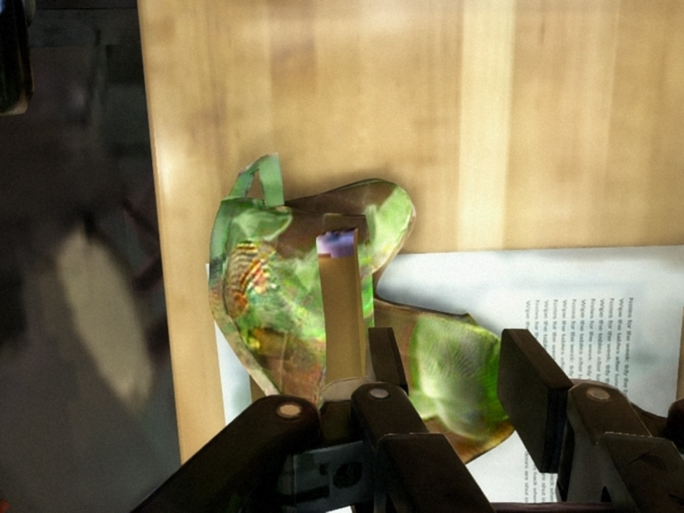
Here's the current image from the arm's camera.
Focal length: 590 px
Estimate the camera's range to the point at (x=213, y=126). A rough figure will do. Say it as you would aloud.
thirty-four centimetres
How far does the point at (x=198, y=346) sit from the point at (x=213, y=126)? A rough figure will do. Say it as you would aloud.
fourteen centimetres
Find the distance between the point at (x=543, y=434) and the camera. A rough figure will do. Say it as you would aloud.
thirteen centimetres
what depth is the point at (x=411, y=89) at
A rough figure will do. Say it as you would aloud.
thirty-two centimetres
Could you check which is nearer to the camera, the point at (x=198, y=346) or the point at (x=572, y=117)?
the point at (x=572, y=117)
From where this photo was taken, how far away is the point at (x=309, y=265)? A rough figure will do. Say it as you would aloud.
thirty centimetres
